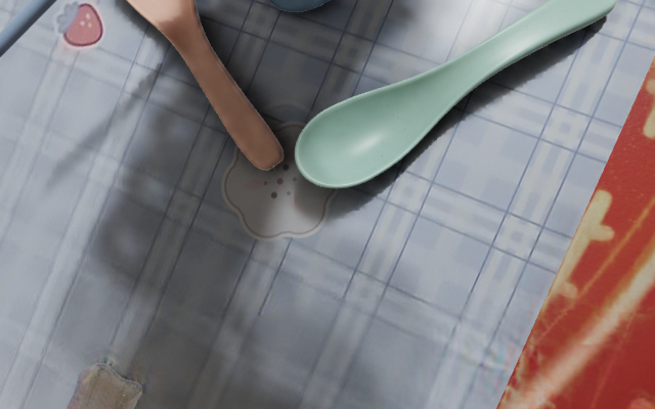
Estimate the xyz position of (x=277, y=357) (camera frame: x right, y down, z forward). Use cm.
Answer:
(-2.4, 7.4, 19.7)

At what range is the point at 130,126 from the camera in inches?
8.54

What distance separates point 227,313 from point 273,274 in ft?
0.102

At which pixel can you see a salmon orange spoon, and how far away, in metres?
(185,35), 0.199 metres

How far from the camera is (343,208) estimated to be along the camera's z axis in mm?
194

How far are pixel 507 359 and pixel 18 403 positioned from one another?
0.256 metres

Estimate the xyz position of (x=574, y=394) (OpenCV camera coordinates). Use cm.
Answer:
(10.6, 8.1, 17.3)

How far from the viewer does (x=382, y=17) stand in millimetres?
195

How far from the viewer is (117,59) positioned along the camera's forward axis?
8.67 inches

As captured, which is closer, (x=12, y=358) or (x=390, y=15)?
(x=390, y=15)

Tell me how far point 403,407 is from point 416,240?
0.076 metres

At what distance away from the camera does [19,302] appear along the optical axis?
0.225m

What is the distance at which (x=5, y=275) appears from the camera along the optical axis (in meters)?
0.227

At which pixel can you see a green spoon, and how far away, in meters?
[420,102], 0.183 meters

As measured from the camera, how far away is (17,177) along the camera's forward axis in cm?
22.8

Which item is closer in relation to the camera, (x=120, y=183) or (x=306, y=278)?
(x=306, y=278)

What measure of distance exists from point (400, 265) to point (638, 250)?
0.326 feet

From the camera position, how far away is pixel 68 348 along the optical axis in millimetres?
218

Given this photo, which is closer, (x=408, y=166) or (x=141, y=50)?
(x=408, y=166)
